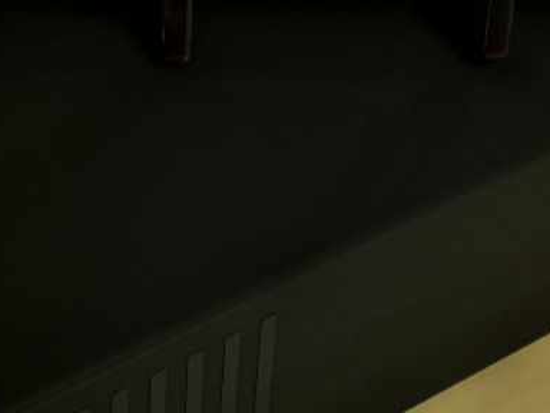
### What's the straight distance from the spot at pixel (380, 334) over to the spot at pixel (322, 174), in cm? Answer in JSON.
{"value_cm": 5.1}

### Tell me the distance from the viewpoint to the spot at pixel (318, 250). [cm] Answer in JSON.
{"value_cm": 59.6}

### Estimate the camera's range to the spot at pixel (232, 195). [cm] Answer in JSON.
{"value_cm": 60.9}

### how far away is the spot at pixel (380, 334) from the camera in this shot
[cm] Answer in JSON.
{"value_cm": 63.4}

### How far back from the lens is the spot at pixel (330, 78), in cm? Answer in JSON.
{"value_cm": 64.9}

